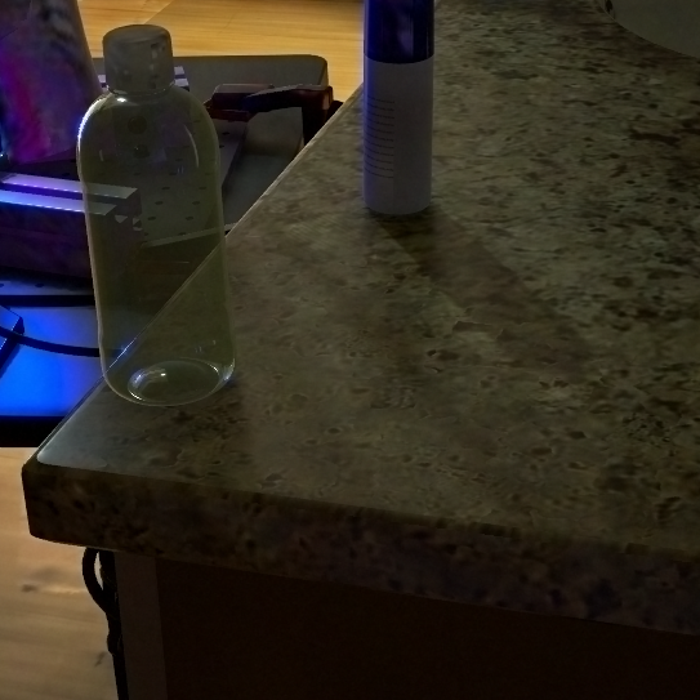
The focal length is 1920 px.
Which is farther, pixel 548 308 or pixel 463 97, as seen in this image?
pixel 463 97

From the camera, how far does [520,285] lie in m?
0.916

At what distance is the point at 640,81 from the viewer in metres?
1.153

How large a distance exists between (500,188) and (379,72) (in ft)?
0.341

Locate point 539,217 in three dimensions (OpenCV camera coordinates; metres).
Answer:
(0.097, -0.068, 0.985)

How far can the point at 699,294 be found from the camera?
898mm

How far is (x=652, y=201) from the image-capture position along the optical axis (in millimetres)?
995

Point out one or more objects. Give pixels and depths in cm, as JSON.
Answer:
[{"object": "white bottle", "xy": [391, 110], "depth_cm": 96.6}, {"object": "clear plastic bottle", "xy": [142, 186], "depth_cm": 77.1}]

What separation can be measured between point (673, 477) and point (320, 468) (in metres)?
0.141

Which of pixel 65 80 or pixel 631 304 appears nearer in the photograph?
pixel 631 304

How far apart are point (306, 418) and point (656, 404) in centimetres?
14.8

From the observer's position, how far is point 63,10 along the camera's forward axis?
4.015 feet

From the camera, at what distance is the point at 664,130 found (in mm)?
1081

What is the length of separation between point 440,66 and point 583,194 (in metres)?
0.219

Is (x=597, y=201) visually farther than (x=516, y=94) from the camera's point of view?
No

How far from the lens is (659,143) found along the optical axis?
3.494 feet

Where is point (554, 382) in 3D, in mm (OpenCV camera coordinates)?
(89, 14, 830)

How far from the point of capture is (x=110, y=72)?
77.0 cm
